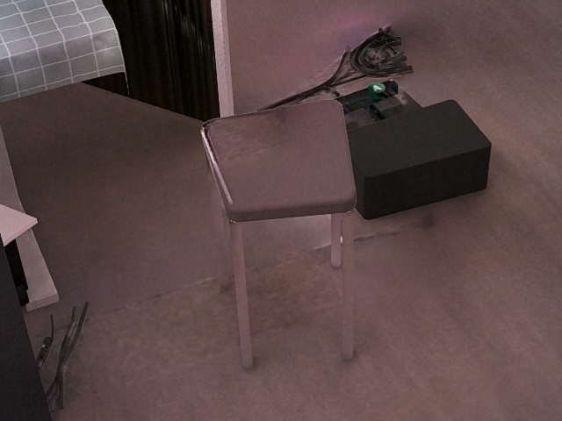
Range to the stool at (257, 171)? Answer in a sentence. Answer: From the viewpoint of this photo, the stool at (257, 171) is 211 cm away.
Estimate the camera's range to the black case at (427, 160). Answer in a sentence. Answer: The black case at (427, 160) sits 258 cm from the camera.
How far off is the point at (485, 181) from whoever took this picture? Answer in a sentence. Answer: The point at (485, 181) appears at a camera distance of 268 cm.
